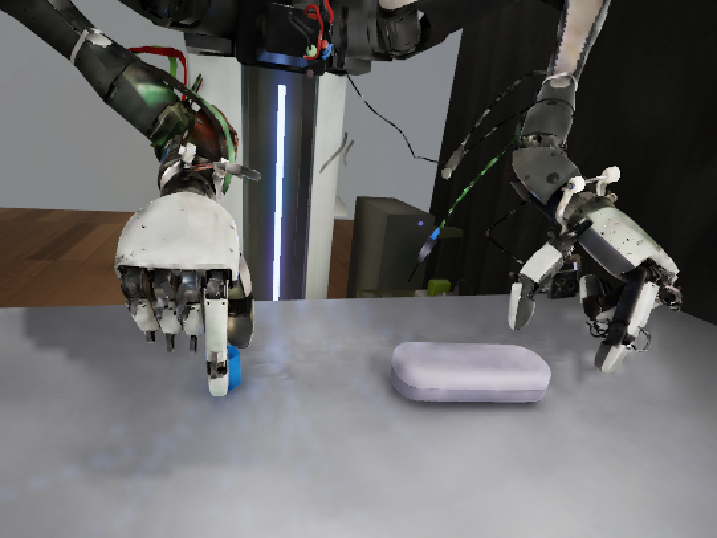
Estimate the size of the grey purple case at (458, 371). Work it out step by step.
True size ≈ 15.8 cm
Endpoints: (389, 371), (549, 371)
Size in the image = 549 - 389 = 160 px
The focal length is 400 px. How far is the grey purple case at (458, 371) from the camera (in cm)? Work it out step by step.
Distance = focal length × true size / size in the image = 400 × 15.8 / 160 = 39.5 cm
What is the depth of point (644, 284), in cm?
36.8
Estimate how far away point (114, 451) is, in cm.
30.6
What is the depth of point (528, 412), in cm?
39.5
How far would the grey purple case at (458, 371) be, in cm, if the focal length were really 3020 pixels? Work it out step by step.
Distance = focal length × true size / size in the image = 3020 × 15.8 / 160 = 298.2 cm
